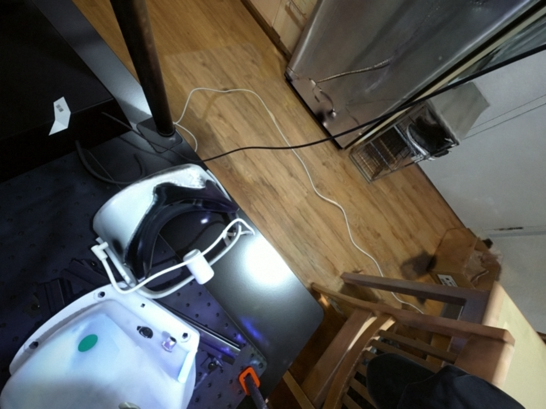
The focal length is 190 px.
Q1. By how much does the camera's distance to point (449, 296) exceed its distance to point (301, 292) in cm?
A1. About 30.8cm further away.

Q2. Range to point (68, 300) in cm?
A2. The camera is 27.7cm from point (68, 300).

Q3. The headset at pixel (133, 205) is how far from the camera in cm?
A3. Somewhere near 27.1cm.

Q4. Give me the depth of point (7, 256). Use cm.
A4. Depth: 27.8cm.

